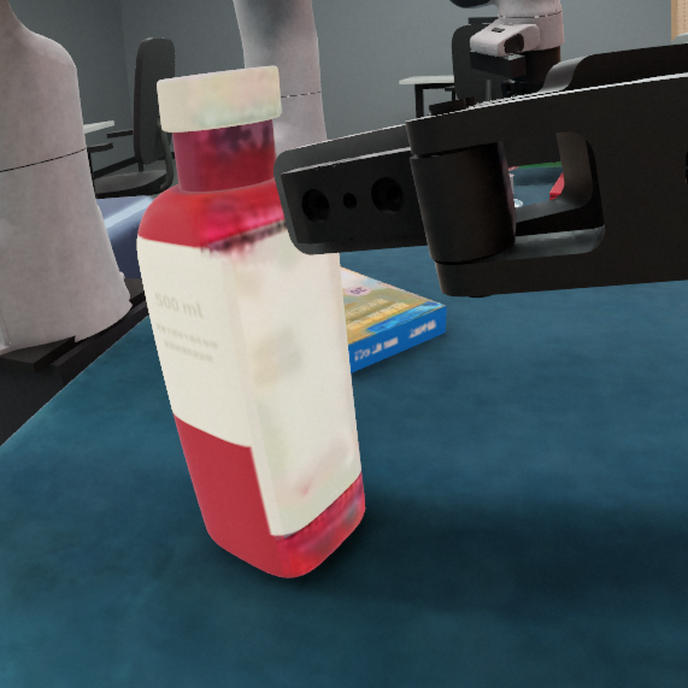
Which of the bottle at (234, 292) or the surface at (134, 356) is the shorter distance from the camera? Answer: the bottle at (234, 292)
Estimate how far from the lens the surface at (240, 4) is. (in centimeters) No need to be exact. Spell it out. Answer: seventy-five centimetres
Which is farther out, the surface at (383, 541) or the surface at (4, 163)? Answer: the surface at (4, 163)
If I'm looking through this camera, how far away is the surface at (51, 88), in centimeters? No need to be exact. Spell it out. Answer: forty-one centimetres
